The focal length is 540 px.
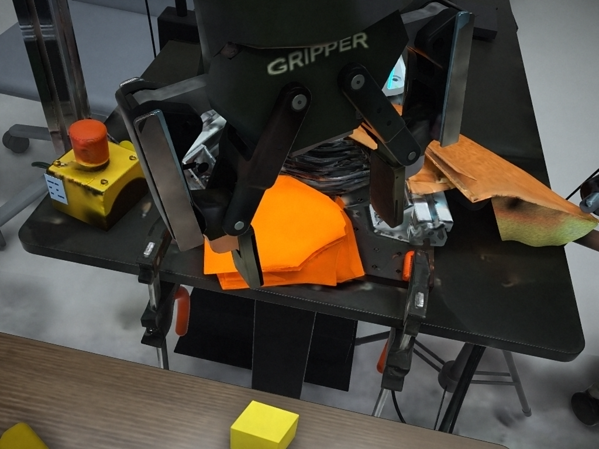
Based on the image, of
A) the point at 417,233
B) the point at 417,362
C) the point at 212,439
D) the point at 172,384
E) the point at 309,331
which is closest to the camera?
the point at 212,439

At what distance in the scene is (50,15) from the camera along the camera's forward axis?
21.51 inches

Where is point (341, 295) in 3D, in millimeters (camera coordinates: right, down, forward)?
(43, 73, 561)

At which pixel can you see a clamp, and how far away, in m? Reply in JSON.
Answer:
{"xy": [166, 294], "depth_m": 0.593}

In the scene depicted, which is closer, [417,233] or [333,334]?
[417,233]

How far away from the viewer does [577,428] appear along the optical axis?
1.252 metres

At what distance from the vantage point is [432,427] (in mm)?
1221

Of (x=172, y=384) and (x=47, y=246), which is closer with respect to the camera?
(x=172, y=384)

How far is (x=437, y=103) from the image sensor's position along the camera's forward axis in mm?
241

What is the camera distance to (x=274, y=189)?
0.610 metres

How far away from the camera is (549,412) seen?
4.178ft

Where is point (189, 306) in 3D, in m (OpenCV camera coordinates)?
(-0.141, 0.105, 0.695)

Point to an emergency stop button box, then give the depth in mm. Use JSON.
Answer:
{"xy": [93, 185], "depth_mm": 561}

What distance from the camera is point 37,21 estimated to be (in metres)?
0.566

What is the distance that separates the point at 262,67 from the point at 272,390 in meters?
0.740

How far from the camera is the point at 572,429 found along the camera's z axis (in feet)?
4.096

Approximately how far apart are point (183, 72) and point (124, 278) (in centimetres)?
75.5

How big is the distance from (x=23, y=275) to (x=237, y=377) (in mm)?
626

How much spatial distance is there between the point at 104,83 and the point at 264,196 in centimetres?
81.3
